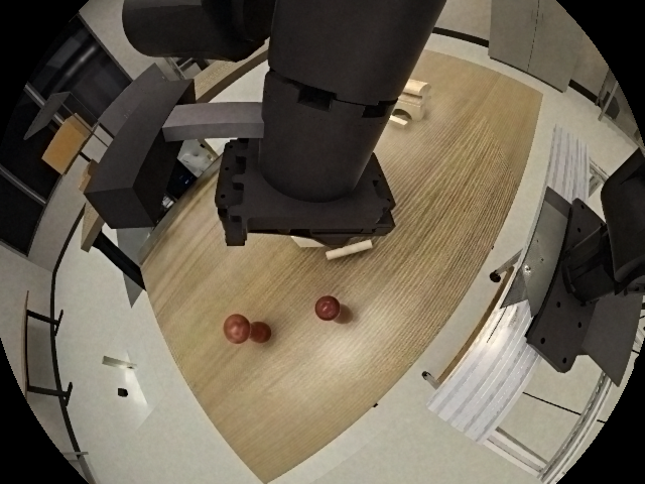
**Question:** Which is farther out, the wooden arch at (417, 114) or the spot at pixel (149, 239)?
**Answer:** Between the wooden arch at (417, 114) and the spot at pixel (149, 239), the one lying at greater depth is the spot at pixel (149, 239).

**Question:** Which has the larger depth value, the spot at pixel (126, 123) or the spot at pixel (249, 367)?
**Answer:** Of the spot at pixel (126, 123) and the spot at pixel (249, 367), the more remote from the camera is the spot at pixel (249, 367).

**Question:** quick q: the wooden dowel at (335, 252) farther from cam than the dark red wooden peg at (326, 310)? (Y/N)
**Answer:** Y

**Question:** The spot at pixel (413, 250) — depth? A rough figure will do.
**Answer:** The camera sees the spot at pixel (413, 250) at a depth of 0.22 m.

